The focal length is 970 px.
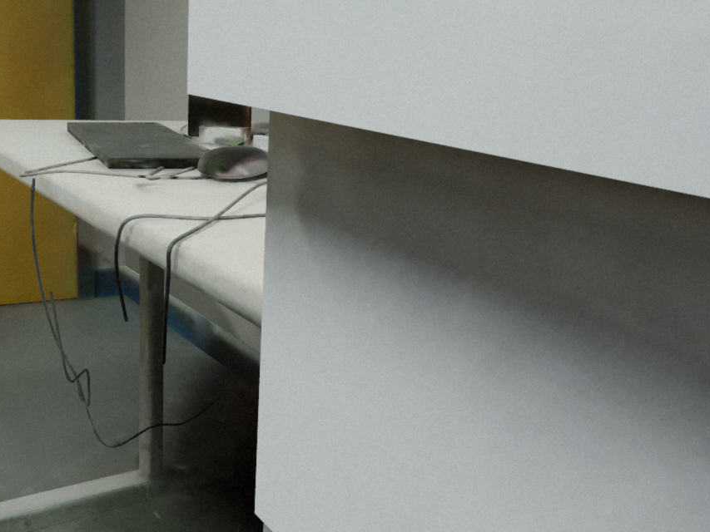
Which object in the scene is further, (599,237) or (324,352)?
(324,352)

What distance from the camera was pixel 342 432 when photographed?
0.812 ft

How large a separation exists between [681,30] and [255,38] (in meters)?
0.130

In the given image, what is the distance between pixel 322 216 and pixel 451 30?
9.4cm

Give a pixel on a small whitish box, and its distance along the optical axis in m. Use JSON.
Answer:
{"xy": [220, 135], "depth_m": 1.487}

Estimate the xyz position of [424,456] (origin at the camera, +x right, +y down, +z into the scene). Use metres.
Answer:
(0.016, 0.042, 0.215)

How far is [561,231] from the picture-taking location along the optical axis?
0.564ft

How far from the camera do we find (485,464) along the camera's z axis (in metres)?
0.196

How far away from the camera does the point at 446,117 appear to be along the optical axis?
166 millimetres

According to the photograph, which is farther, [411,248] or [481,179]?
[411,248]

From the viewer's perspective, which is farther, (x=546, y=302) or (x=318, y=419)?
(x=318, y=419)

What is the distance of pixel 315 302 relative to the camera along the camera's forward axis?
0.840ft

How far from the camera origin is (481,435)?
0.196m

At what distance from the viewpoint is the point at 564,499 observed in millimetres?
176

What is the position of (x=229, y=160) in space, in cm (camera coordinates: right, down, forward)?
(-14.4, -12.2, 112.0)

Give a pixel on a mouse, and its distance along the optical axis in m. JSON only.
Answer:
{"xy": [255, 160], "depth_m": 1.146}

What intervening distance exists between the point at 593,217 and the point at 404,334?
0.066 m

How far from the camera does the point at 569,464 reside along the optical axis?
17.4 cm

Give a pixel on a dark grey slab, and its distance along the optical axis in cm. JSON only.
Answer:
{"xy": [136, 151], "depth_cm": 124.2}

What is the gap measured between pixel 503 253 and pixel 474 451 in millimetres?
43
